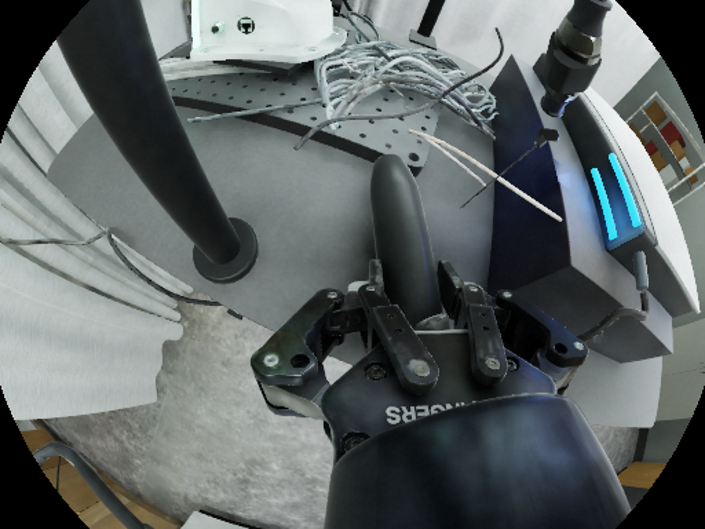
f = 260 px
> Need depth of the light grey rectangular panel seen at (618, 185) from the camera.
Approx. 4.4 in
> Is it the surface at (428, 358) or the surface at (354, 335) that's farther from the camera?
The surface at (354, 335)
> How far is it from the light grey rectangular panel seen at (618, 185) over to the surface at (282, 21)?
Approx. 13.6 in
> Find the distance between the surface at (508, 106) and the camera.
Approx. 9.7 in
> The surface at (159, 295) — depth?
Approx. 32.1 in
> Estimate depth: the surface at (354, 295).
Approx. 5.1 in
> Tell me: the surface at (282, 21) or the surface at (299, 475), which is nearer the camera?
The surface at (282, 21)
